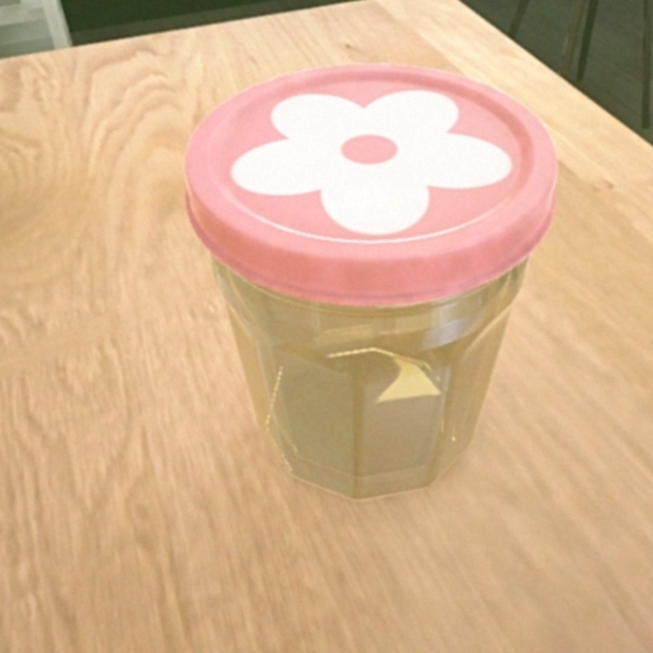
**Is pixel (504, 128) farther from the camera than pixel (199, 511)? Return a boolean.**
false

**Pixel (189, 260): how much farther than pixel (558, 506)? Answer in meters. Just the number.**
0.084

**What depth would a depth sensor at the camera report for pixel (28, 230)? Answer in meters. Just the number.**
0.307

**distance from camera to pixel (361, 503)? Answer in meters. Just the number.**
0.208

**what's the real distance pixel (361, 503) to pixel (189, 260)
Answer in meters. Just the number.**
0.129

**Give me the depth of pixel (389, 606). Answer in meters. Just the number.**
0.187

